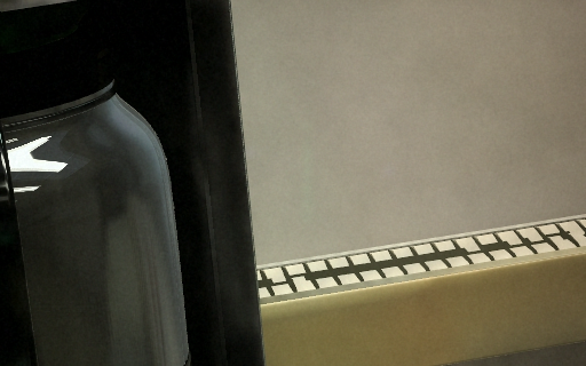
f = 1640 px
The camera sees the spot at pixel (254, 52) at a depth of thirty-seven inches.
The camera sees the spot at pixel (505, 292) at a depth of thirty-six inches.
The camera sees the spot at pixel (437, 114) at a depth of thirty-eight inches.
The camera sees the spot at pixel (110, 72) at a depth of twenty-two inches.
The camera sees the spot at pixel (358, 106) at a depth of thirty-seven inches.
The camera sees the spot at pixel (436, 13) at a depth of thirty-seven inches.
